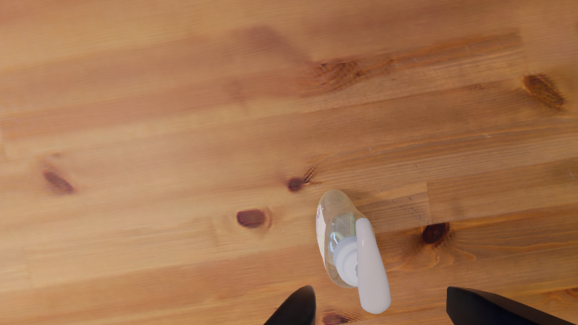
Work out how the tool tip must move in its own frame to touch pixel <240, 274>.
left 0.104 m, down 0.051 m, forward 0.188 m
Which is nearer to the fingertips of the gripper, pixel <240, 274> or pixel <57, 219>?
pixel <240, 274>
